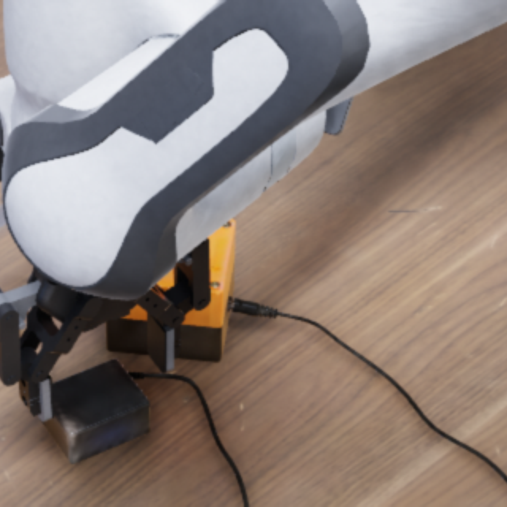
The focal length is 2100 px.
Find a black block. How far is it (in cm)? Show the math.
Location: (103, 396)
Edges: (47, 429), (142, 392)
Size in the image = sqrt((142 - 47)^2 + (429 - 392)^2) = 102 px
Real size ≈ 6.4 cm
Distance = focal length * real size / size in the image = 2100 * 6.4 / 102 = 131.8 cm
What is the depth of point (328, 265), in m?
1.434
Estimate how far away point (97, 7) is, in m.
1.040
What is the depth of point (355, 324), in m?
1.393
